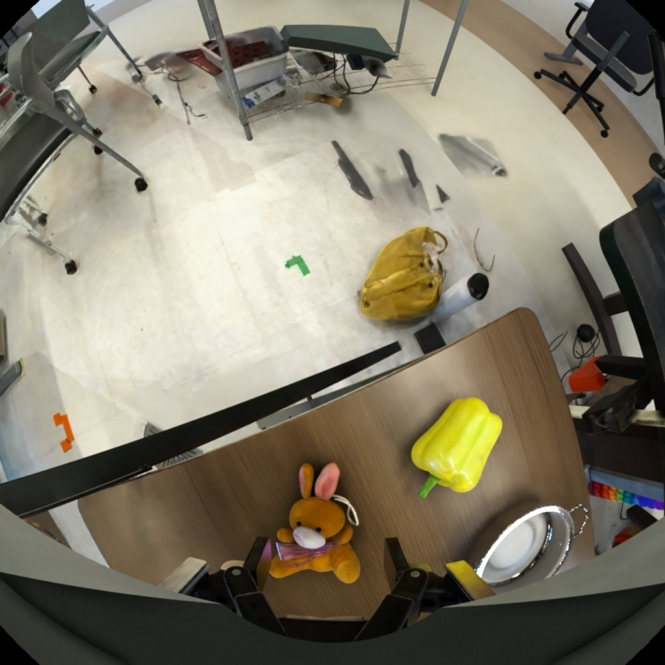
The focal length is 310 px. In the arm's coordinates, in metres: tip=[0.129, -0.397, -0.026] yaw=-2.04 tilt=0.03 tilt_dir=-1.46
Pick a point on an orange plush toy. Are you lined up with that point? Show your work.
Orange plush toy: at (328, 552)
Spot straight below the gripper: (326, 537)
Error right in the picture ≈ 0.001 m
Error up in the picture ≈ -0.012 m
Picture right, in the arm's axes = (cos(yaw), sin(yaw)) = (cos(-2.04), sin(-2.04)) = (-0.452, -0.892)
Picture up, in the arm's axes = (-sin(yaw), cos(yaw)) = (0.892, -0.452)
Move = error right * picture right + error up * picture up = 0.001 * (-0.452, -0.892) + (-0.012) * (0.892, -0.452) = (-0.011, 0.005) m
New position = tip + move = (0.129, -0.397) + (-0.011, 0.005) = (0.118, -0.392) m
Distance to move = sqrt((-0.011)^2 + 0.005^2) = 0.012 m
Lined up (within 0.02 m)? 0.012 < 0.02, so yes
